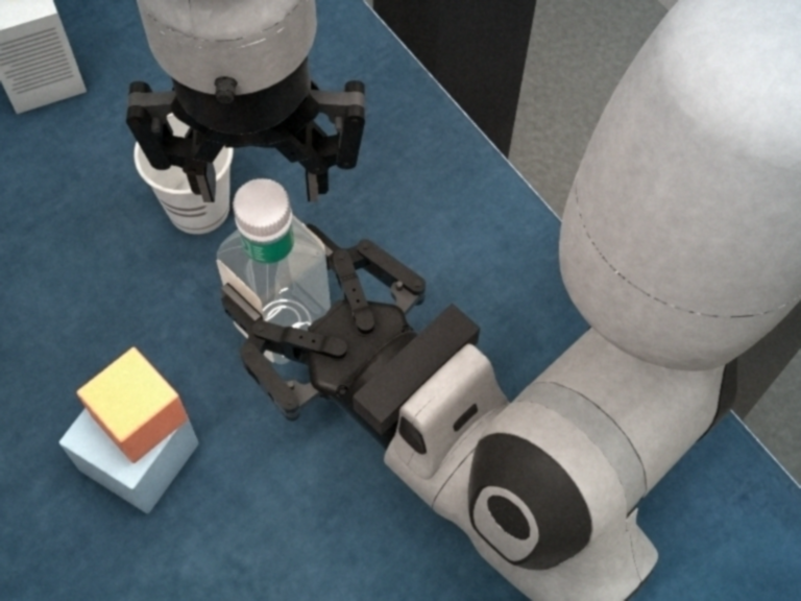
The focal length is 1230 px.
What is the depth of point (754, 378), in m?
1.29
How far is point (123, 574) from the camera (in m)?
0.89
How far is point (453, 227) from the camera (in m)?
1.01
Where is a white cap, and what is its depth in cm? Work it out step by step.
Location: (267, 201)
Edges: (256, 179), (267, 235)
Apparent size = sqrt((267 - 256)**2 + (235 - 179)**2) = 57 px
Real size ~ 3.8 cm
Distance = focal length * real size / apparent size = 1230 * 3.8 / 57 = 82.0 cm
